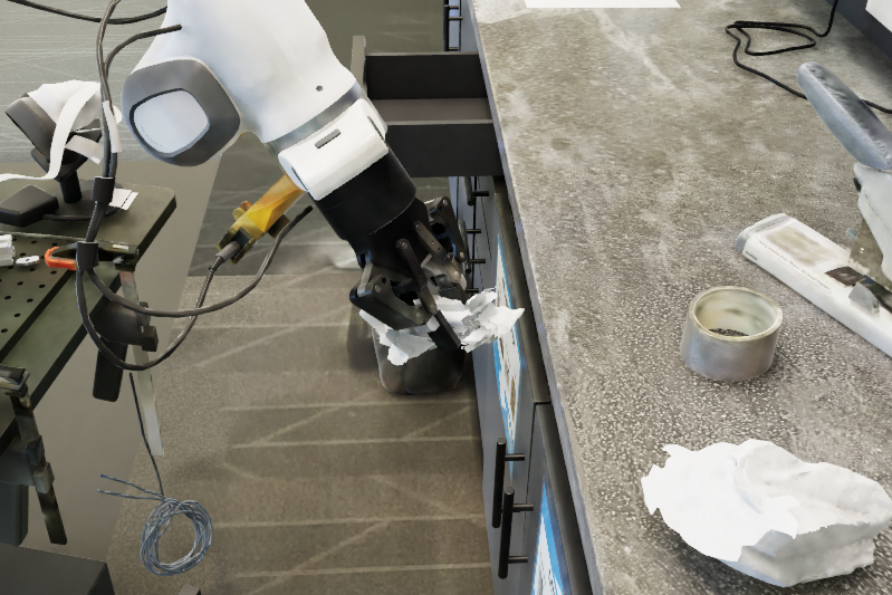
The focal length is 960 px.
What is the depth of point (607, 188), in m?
1.146
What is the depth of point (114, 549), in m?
1.728
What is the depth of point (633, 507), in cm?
74.3
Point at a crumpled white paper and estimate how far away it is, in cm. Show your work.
Location: (751, 495)
Endpoints: (741, 572), (785, 449)
Size in the image = √((785 − 741)² + (572 − 449)²) = 131 px
Real size ≈ 9.1 cm
Depth = focal length × real size ÷ size in the image = 960 × 9.1 ÷ 131 = 66.7 cm
